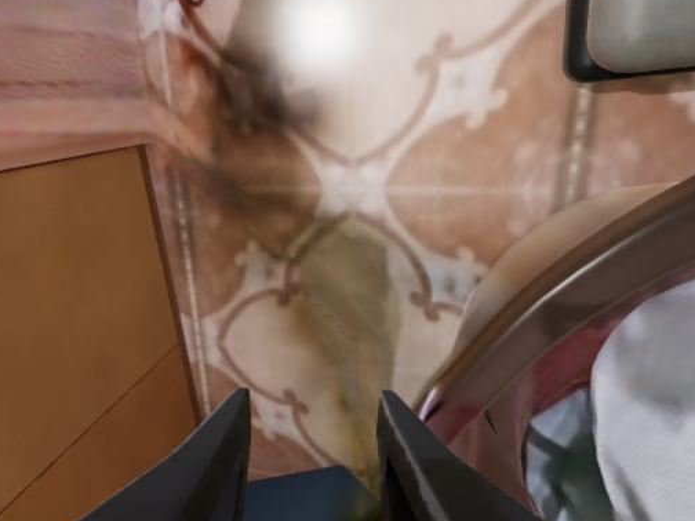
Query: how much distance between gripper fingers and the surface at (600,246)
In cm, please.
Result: Around 26.2 cm
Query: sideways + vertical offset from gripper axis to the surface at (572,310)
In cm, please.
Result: 16.7 cm right, 8.0 cm down
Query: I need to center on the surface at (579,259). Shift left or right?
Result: Right
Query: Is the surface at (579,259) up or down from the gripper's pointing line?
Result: Down
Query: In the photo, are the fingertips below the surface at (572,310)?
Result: Yes
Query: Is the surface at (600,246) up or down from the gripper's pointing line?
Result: Down
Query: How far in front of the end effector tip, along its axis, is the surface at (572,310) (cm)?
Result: Around 18.3 cm
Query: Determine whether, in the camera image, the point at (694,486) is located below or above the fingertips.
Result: Below
